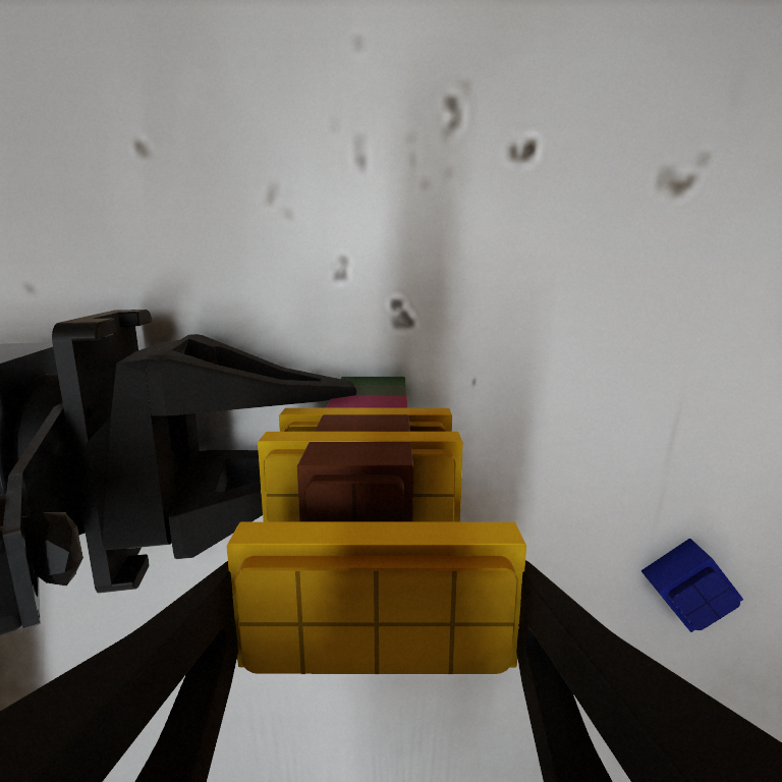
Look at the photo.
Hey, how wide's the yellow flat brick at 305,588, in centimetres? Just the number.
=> 3.2
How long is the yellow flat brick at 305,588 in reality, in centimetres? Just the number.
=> 6.0
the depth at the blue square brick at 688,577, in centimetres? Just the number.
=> 25.1
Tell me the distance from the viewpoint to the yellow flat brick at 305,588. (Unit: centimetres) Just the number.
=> 10.1
